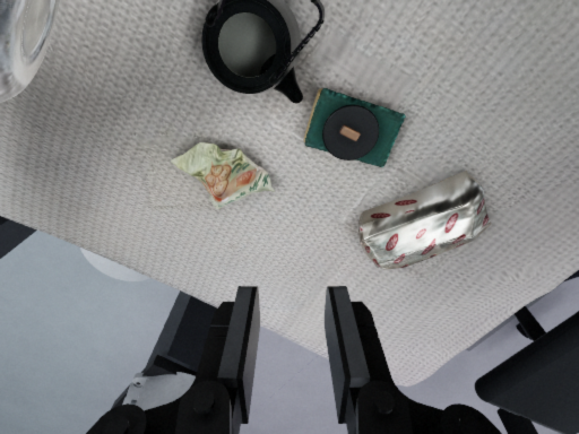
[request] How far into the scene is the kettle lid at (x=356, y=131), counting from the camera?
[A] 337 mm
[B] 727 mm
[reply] A
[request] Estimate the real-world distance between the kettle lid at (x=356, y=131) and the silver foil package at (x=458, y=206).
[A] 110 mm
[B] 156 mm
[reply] B
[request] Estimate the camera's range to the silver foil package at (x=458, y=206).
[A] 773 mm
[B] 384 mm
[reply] B
